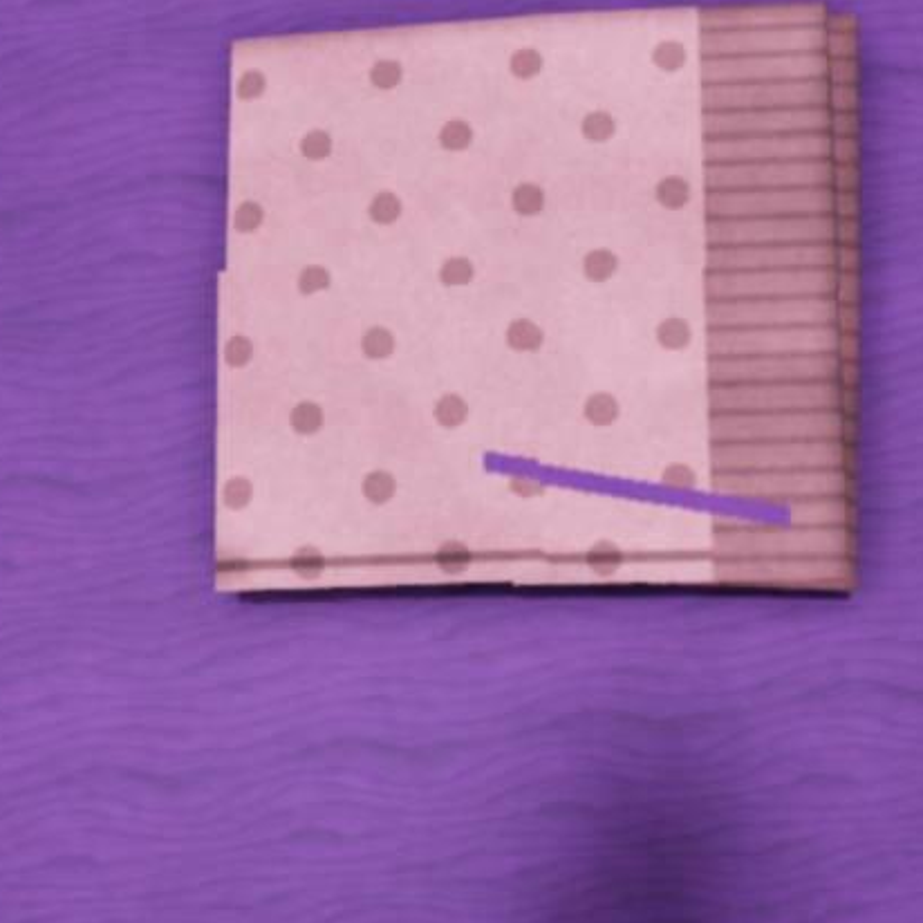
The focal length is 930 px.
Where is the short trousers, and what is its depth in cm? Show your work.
Pixel: (657, 343)
Opposite edges: (217, 295), (860, 295)
Size in the image = 860 - 217 = 643 px
Real size ~ 16.0 cm
Depth = focal length * real size / size in the image = 930 * 16.0 / 643 = 23.1 cm
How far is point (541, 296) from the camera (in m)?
0.23
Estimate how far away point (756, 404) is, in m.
0.22
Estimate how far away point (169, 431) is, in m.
0.25
